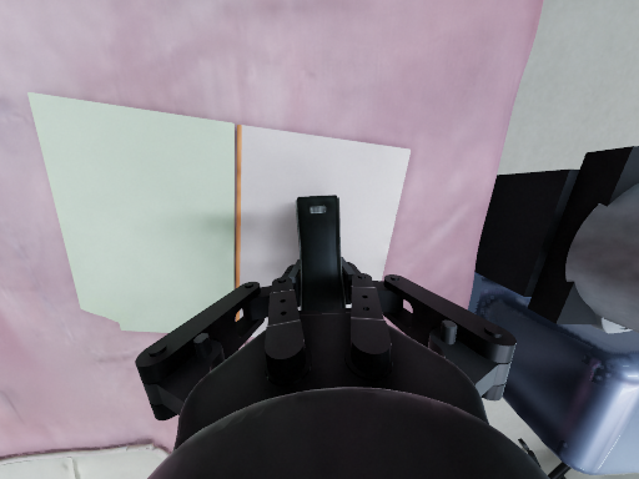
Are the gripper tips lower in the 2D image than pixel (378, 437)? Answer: No
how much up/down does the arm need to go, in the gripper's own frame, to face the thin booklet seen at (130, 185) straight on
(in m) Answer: Up 0.07 m
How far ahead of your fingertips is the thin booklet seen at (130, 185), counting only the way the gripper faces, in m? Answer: 0.03 m
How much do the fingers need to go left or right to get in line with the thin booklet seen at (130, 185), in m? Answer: Left 0.16 m
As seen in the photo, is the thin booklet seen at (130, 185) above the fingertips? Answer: Yes
